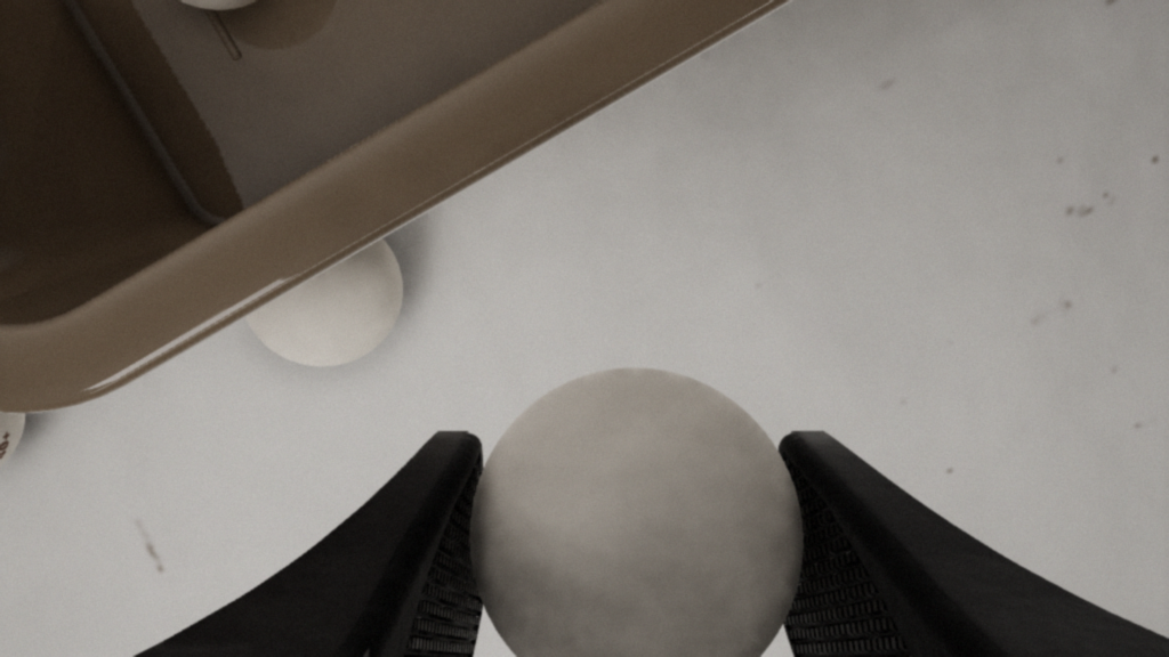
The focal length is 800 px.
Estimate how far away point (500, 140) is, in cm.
13.6
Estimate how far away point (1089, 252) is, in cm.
23.1
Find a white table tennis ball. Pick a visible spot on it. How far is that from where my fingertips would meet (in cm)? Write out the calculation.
Where the fingertips would meet: pixel (629, 489), depth ≈ 11.0 cm
White table tennis ball: pixel (661, 475), depth ≈ 8.2 cm
Forward = object depth − fingertip depth = 8.2 − 11.0 = -2.8 cm
Right of the fingertips ≈ 0.2 cm
Down from the fingertips ≈ -0.7 cm
Straight-line distance = √(forward² + right² + down²) = √((-2.8)² + 0.2² + (-0.7)²) = 2.9 cm
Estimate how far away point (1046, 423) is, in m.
0.234
